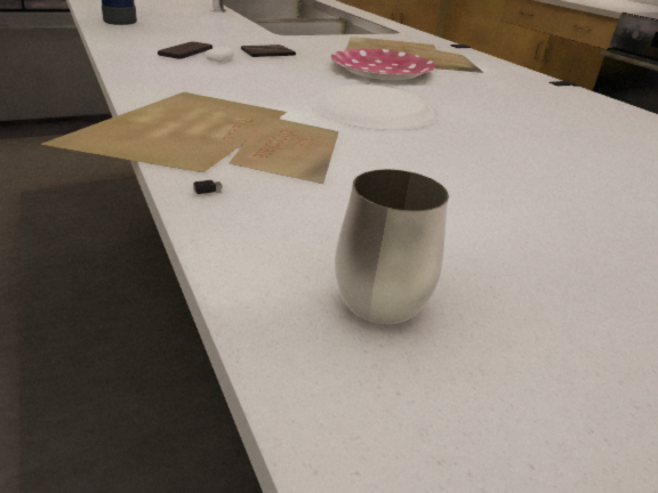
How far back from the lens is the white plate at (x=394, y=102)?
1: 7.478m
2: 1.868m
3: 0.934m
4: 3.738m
3
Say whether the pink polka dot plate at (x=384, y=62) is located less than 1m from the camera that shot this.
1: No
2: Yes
1
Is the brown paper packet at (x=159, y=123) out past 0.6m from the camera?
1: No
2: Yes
2
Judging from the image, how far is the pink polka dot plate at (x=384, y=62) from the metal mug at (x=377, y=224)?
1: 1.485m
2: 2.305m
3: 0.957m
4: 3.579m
3
